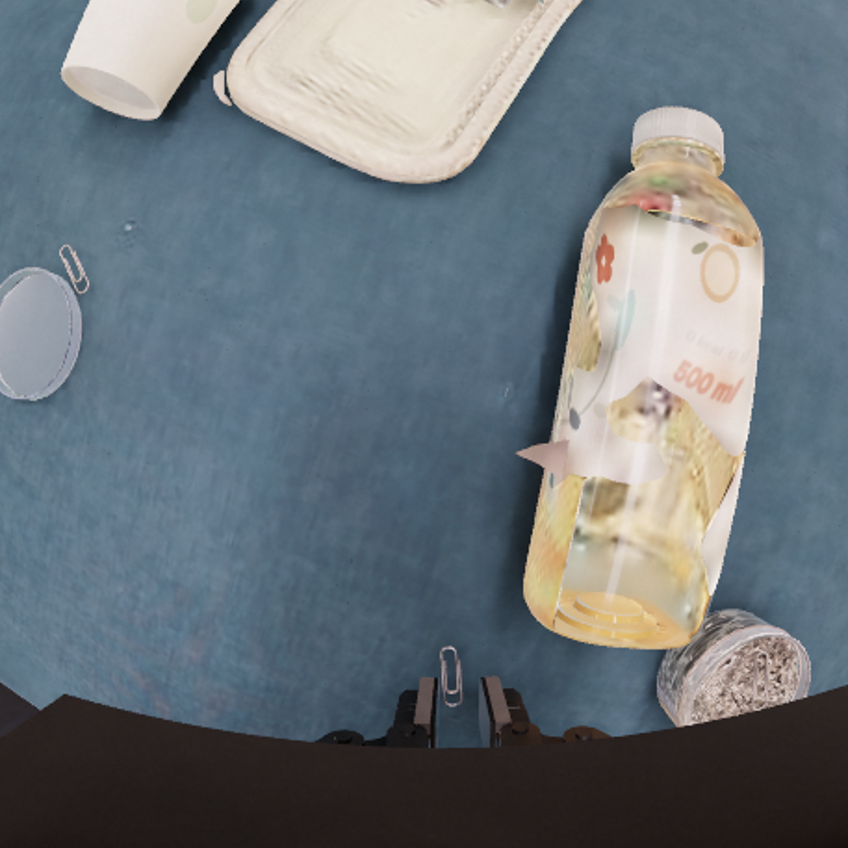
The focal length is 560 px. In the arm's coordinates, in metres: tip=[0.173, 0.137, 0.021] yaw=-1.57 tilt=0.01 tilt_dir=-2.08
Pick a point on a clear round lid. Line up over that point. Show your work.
Clear round lid: pixel (21, 336)
Spot straight below the gripper: (457, 678)
Gap right in the image ≈ -0.203 m
Gap up in the image ≈ 0.140 m
Image right, in the arm's axes = (cos(yaw), sin(yaw)) = (cos(-1.57), sin(-1.57)) = (0.001, -1.000)
Image up, in the arm's axes = (-sin(yaw), cos(yaw)) = (1.000, 0.001)
Move = gap right · image right + gap up · image up = -0.203 · (0.001, -1.000) + 0.140 · (1.000, 0.001) = (0.140, 0.203) m
New position = tip + move = (0.173, 0.137) + (0.140, 0.203) = (0.313, 0.340) m
Length of the move = √(0.140² + 0.203²) = 0.247 m
Lined up before moving (within 0.02 m)? 0.247 ≥ 0.02, so no
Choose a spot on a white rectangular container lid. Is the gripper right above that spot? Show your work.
White rectangular container lid: pixel (381, 65)
Spot straight below the gripper: (457, 678)
Gap right in the image ≈ -0.031 m
Gap up in the image ≈ 0.258 m
Image right, in the arm's axes = (cos(yaw), sin(yaw)) = (cos(-1.57), sin(-1.57)) = (0.001, -1.000)
Image up, in the arm's axes = (-sin(yaw), cos(yaw)) = (1.000, 0.001)
Move = gap right · image right + gap up · image up = -0.031 · (0.001, -1.000) + 0.258 · (1.000, 0.001) = (0.258, 0.031) m
New position = tip + move = (0.173, 0.137) + (0.258, 0.031) = (0.431, 0.168) m
Length of the move = √(0.258² + 0.031²) = 0.260 m
Lined up (within 0.02 m)? 0.260 ≥ 0.02, so no
